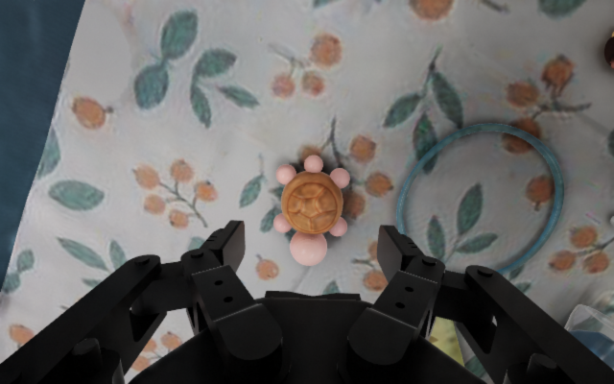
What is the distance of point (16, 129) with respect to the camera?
0.215 metres

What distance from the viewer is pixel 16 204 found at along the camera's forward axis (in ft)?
0.760

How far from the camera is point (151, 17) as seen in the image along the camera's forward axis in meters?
0.192

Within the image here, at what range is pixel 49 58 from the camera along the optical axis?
0.659ft

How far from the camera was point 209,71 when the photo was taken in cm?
20.0

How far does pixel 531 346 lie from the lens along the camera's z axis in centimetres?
7.0

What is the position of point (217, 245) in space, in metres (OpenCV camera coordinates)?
(-0.039, 0.023, 0.117)

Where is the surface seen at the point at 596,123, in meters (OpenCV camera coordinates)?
(0.221, -0.052, 0.204)

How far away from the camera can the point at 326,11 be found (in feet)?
0.619

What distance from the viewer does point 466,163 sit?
0.702ft

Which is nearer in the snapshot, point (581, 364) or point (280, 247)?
point (581, 364)

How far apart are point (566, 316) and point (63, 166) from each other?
463mm

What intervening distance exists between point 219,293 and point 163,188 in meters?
0.179

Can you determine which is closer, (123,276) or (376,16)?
(123,276)

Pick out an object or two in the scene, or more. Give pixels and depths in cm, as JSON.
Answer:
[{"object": "toy turtle", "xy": [312, 208], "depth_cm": 19.6}, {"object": "blue ring", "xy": [405, 189], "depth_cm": 21.5}]

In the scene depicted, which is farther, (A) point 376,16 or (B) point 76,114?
(B) point 76,114

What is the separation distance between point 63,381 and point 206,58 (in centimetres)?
19.9

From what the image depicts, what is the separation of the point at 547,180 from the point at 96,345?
29.2cm
